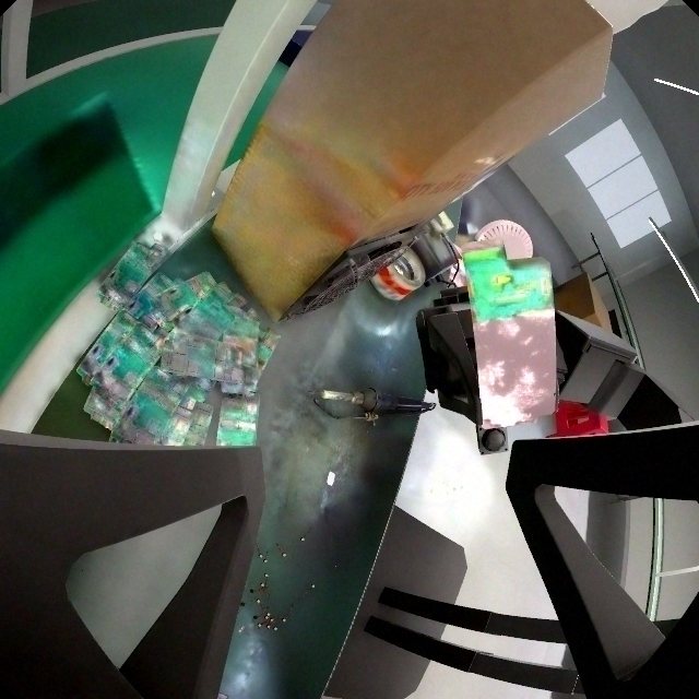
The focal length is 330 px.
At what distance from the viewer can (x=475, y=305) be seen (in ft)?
0.456

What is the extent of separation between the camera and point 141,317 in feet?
0.922

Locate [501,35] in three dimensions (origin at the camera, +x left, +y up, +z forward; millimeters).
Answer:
(-84, 173, 110)

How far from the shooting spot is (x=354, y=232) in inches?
9.60

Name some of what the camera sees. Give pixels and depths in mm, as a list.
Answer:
- soldering iron (366, 401): 382 mm
- piled circuit board (149, 417): 250 mm
- brown cardboard box (383, 75): 163 mm

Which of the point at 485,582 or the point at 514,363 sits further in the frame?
the point at 485,582

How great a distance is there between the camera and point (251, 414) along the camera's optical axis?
317 millimetres

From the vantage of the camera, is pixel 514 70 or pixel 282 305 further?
pixel 282 305

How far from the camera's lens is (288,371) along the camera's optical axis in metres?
0.364

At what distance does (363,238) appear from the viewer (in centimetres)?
25.7

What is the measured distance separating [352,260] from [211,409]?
0.616 ft

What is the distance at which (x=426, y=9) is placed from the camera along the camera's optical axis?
120mm

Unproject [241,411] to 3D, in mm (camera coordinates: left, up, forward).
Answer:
(106, -61, 312)

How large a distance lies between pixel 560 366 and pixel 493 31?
35.5 centimetres

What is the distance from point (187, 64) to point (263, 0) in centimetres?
54.8

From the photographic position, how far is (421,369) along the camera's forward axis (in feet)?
1.610

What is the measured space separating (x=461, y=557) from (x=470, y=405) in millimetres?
1082

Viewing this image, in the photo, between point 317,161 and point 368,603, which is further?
point 368,603
